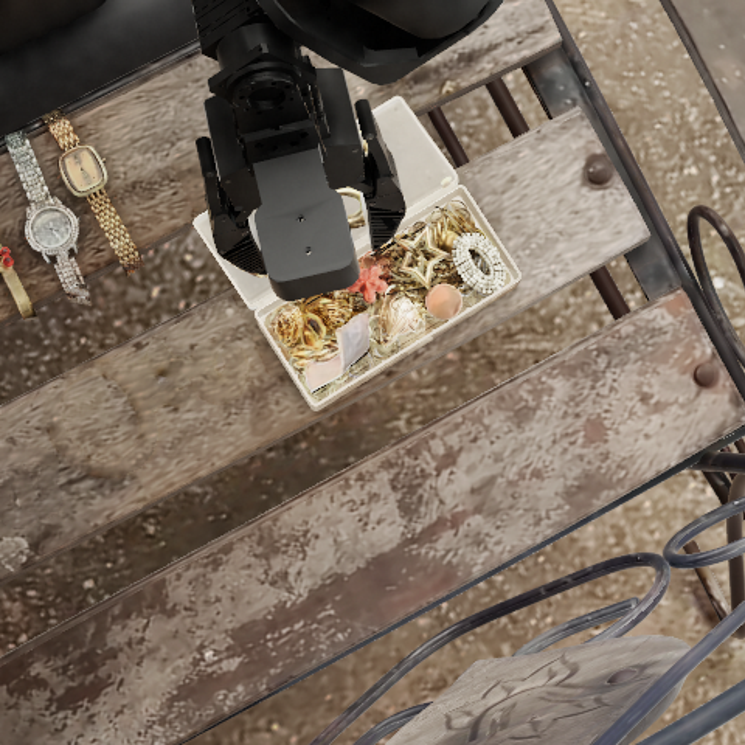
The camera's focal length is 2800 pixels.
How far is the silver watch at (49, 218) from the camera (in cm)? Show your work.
Actual size ≈ 2.9 cm
Opposite edges: (26, 223), (72, 214)
Size in pixels = √((72 − 26)² + (223 − 214)²) = 47 px
Depth = focal length × actual size / size in pixels = 2800 × 2.9 / 47 = 172.8 cm
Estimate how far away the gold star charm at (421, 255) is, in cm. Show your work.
Actual size ≈ 2.6 cm
Opposite edges: (400, 271), (434, 246)
Size in pixels = √((434 − 400)² + (271 − 246)²) = 42 px
Depth = focal length × actual size / size in pixels = 2800 × 2.6 / 42 = 173.3 cm
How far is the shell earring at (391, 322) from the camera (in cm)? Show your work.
Actual size ≈ 3.5 cm
Opposite edges: (379, 339), (413, 295)
Size in pixels = √((413 − 379)² + (339 − 295)²) = 56 px
Depth = focal length × actual size / size in pixels = 2800 × 3.5 / 56 = 175.0 cm
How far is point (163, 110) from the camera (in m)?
1.756
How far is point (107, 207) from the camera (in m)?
1.742
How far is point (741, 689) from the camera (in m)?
1.255
